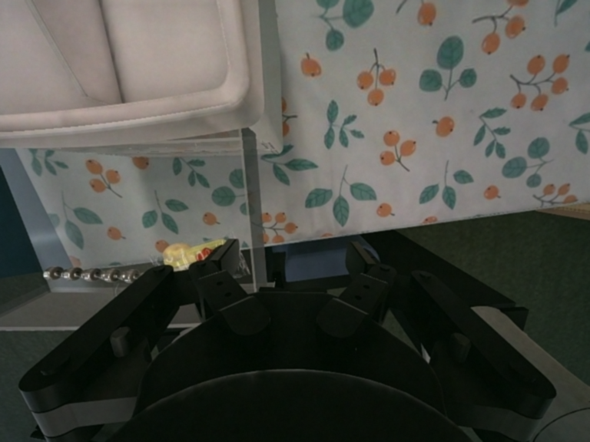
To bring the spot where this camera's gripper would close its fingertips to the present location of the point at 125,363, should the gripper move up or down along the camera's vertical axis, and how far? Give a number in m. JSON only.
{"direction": "down", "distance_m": 0.022}

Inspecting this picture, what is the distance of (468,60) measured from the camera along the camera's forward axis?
243 millimetres

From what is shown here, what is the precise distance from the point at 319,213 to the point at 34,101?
0.263 meters

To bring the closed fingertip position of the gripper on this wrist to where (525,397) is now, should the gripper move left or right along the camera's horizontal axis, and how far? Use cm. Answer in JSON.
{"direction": "right", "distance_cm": 5.9}

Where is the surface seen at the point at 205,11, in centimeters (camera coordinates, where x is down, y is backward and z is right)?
(-8.4, -7.6, -3.6)

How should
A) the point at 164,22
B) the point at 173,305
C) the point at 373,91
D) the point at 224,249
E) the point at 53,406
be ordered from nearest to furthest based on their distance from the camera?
1. the point at 53,406
2. the point at 164,22
3. the point at 173,305
4. the point at 224,249
5. the point at 373,91

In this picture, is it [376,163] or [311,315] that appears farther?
[376,163]

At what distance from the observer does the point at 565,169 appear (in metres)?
0.279

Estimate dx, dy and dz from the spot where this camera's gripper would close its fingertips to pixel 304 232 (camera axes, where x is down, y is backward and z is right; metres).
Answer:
(-0.005, -0.148, 0.017)

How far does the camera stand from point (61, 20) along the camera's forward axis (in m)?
0.062

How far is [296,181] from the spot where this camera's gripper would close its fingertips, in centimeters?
15.1

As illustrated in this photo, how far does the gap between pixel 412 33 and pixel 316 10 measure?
0.122 m

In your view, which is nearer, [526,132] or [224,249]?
[224,249]

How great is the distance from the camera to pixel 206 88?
0.083 m

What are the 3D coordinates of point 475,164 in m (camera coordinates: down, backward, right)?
(-0.082, -0.276, 0.263)

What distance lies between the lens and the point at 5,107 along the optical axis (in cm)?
8.4

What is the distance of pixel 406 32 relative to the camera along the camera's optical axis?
0.770 ft

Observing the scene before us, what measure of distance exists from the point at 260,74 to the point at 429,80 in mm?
279

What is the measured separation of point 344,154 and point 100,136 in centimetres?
25.3

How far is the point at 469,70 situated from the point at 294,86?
226 millimetres

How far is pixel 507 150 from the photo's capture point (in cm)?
27.1

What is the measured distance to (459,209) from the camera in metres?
0.294

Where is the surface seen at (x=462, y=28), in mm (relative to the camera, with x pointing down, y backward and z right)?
(-237, -234, 206)

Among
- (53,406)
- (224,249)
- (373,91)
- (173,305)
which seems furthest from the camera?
(373,91)

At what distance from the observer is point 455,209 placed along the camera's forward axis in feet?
0.963

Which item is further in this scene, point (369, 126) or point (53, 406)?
point (369, 126)

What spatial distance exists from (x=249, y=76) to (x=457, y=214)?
0.357 metres
